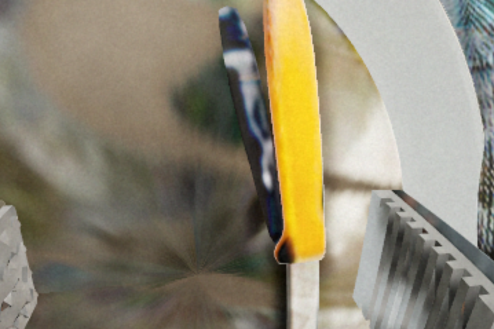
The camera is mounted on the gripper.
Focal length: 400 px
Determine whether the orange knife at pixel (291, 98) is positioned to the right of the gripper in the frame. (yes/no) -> yes
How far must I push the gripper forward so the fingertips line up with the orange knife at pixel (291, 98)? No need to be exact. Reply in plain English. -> The approach depth from the fingertips to the orange knife at pixel (291, 98) is about 6 centimeters.
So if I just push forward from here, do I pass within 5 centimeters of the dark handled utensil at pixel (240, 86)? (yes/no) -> yes
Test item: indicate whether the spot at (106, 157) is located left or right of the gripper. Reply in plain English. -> Horizontally, the spot at (106, 157) is offset from the gripper to the left.
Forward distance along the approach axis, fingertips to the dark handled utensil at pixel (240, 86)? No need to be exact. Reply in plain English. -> In the pointing direction, the distance still to close between the jaws and the dark handled utensil at pixel (240, 86) is 6 centimeters.
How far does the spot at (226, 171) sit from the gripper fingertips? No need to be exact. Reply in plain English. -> Right now, the spot at (226, 171) is 5 centimeters from the gripper tips.
